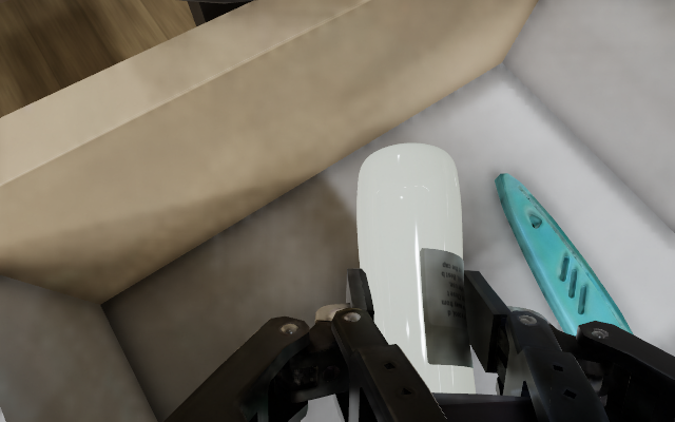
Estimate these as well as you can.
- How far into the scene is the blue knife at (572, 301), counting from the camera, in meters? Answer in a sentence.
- Measured from the camera, the blue knife at (572, 301) is 0.184 meters away.
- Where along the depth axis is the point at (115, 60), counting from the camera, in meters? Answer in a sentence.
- Looking through the camera, the point at (115, 60) is about 1.117 meters away.
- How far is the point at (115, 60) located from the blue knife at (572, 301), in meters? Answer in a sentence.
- The Euclidean distance from the point at (115, 60) to the blue knife at (572, 301) measures 1.253 meters.
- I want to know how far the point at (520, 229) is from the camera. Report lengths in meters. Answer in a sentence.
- Seen from the camera, the point at (520, 229) lies at a depth of 0.196 meters.
